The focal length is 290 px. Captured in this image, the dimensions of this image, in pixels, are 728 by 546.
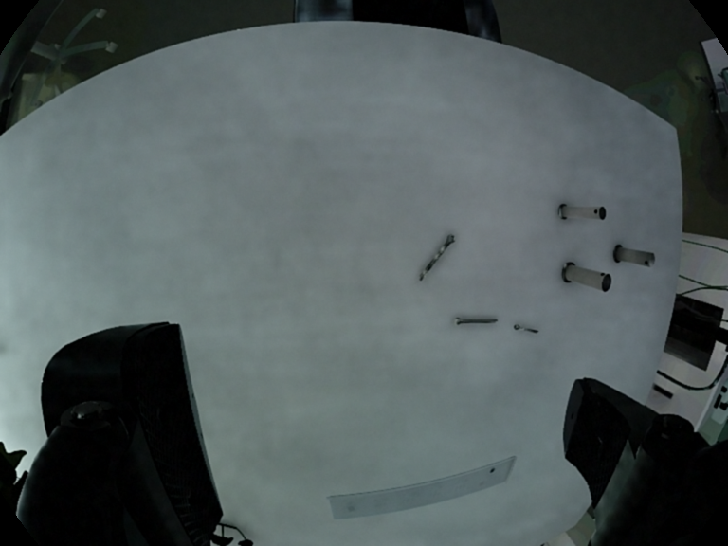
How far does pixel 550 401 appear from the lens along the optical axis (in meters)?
0.34

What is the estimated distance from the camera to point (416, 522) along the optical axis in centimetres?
36.1

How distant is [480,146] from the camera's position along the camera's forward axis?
0.856 feet

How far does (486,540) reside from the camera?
16.64 inches

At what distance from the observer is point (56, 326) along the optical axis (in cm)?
22.7

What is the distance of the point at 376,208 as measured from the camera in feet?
0.85

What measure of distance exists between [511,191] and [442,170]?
83 millimetres

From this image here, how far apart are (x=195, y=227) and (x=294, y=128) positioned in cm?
12.9

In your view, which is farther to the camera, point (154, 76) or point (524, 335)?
point (524, 335)

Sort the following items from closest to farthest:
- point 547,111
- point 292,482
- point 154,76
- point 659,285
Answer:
point 154,76, point 547,111, point 292,482, point 659,285

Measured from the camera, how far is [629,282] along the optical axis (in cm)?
33.1

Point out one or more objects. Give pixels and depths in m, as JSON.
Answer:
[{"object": "metal pin", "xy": [577, 210], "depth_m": 0.257}]

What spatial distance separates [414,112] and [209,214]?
0.21 m

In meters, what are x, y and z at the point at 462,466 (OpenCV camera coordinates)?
(0.142, 0.280, 0.342)

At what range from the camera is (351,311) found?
0.27m

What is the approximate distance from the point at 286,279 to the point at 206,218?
9.6 cm

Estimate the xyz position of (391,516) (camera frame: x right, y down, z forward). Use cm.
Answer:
(4.4, 38.3, 34.8)

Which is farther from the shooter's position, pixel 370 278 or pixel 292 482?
pixel 292 482
